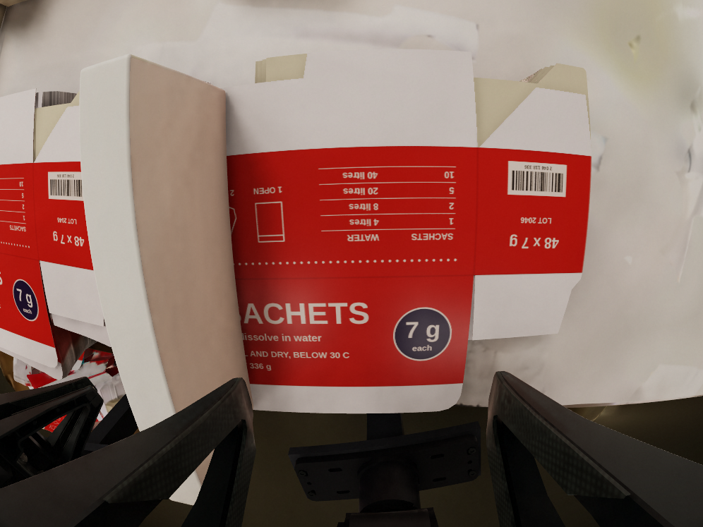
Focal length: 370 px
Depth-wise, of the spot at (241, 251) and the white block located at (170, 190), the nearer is the white block located at (170, 190).
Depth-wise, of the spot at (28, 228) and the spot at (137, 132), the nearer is the spot at (137, 132).
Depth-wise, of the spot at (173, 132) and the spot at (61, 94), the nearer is the spot at (173, 132).
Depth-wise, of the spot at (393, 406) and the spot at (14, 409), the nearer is the spot at (14, 409).
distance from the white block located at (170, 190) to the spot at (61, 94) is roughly 0.221m
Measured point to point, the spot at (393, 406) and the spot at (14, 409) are 0.277m apart.
